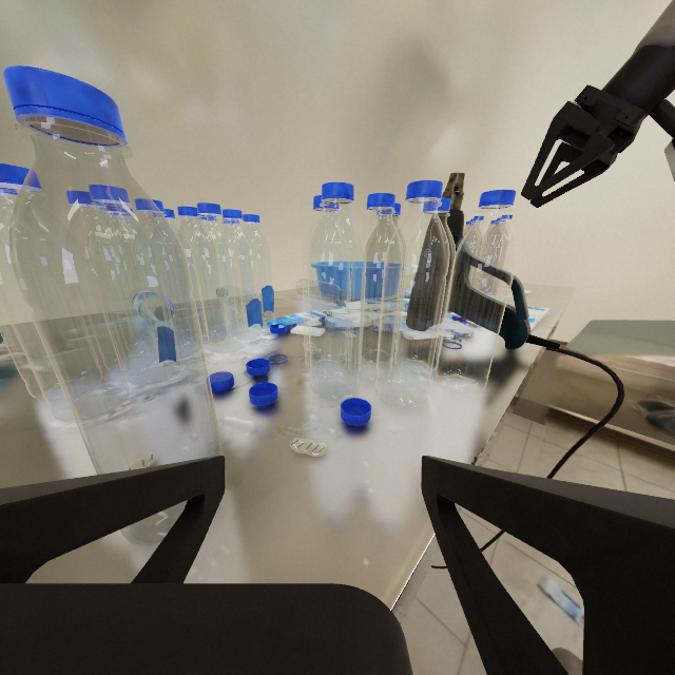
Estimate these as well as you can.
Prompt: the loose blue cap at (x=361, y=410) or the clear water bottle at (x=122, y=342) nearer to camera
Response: clear water bottle

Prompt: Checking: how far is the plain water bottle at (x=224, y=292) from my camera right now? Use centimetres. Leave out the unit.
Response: 34.2

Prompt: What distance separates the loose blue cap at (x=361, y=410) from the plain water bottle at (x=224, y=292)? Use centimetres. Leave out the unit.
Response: 24.3

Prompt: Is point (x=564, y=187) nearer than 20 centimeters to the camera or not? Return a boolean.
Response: False

